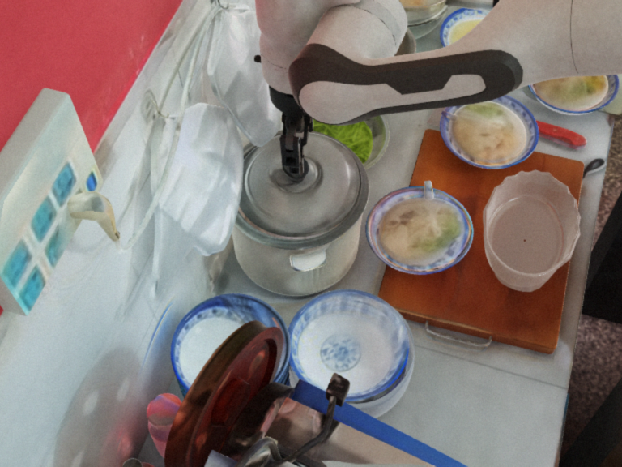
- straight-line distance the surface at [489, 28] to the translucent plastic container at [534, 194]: 2.2ft
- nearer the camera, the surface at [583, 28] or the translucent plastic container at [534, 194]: the surface at [583, 28]
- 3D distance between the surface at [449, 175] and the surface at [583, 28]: 2.3ft
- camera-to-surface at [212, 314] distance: 4.1ft
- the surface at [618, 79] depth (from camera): 5.2ft
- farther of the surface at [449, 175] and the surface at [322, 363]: the surface at [449, 175]
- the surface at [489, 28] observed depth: 2.7ft
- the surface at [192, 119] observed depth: 3.5ft
